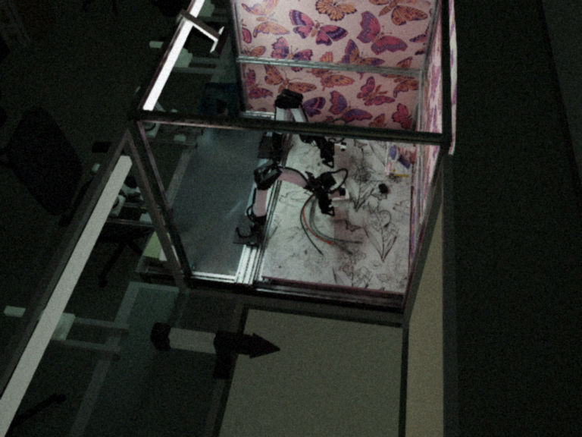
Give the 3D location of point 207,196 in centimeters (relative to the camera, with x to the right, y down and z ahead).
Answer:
(-45.5, -12.2, 298.7)

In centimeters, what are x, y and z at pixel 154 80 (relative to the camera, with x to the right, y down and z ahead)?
(-49.8, -50.3, 201.1)

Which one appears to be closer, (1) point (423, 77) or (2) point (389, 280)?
(2) point (389, 280)

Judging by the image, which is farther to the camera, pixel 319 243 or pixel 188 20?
pixel 319 243

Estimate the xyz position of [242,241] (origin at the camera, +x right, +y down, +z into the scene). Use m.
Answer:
(-0.247, 0.117, 2.777)

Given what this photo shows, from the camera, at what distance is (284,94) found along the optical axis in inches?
112.33

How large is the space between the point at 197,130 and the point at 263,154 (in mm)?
441

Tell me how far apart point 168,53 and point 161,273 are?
108.6 cm

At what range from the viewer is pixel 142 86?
195.9cm

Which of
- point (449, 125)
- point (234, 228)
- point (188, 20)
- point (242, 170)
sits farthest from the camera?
point (242, 170)

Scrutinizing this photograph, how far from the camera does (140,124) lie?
1922mm

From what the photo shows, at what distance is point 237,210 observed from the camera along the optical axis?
2.915 meters

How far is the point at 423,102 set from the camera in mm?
2788

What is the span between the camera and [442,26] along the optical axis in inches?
83.06

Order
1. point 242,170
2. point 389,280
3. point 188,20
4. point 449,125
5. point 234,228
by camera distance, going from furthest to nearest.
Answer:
point 242,170 > point 234,228 > point 389,280 > point 188,20 > point 449,125

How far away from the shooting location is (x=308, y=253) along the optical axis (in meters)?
2.731

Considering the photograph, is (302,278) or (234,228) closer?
(302,278)

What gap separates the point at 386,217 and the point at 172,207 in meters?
1.124

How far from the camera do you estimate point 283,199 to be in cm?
295.6

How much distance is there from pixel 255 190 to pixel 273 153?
0.625 m

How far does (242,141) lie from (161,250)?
0.905m

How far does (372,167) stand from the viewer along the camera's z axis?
3.076m

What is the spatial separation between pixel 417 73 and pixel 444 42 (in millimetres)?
949
